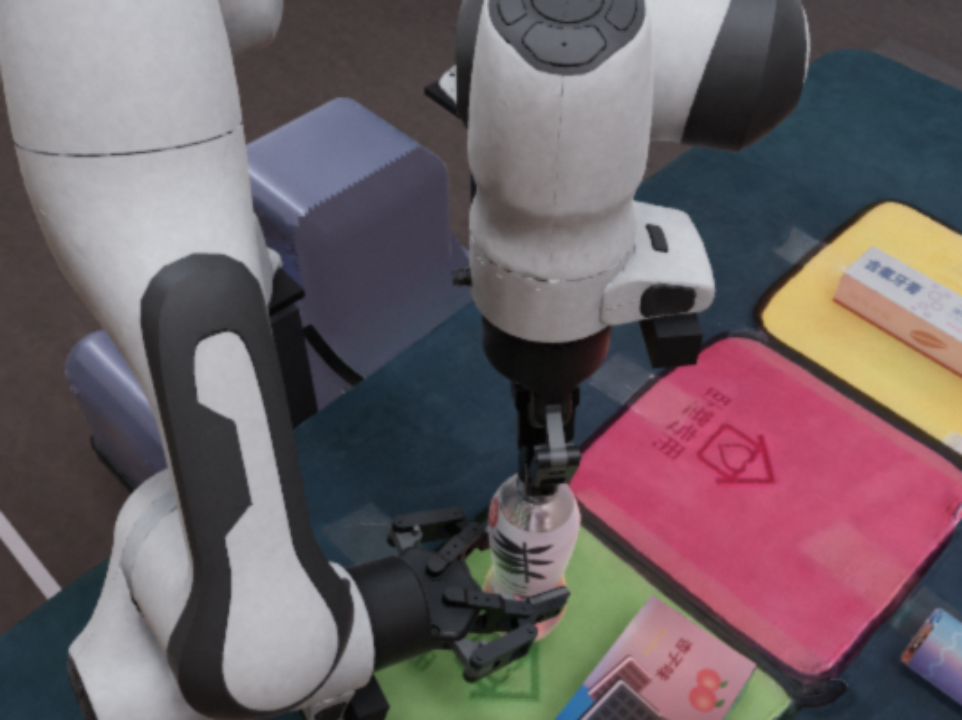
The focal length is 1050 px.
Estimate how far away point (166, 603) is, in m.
0.561
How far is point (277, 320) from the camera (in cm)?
110.3
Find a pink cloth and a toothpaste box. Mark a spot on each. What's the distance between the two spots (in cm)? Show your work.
Pink cloth: pixel (863, 522), depth ~ 94.5 cm
Toothpaste box: pixel (881, 300), depth ~ 107.9 cm
Offset in the image plane ~ 21.7 cm
Depth offset = 107.9 - 94.5 = 13.4 cm
Straight-line distance = sqrt(offset in the image plane**2 + depth offset**2) = sqrt(21.7**2 + 13.4**2) = 25.5 cm
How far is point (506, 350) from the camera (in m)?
0.585
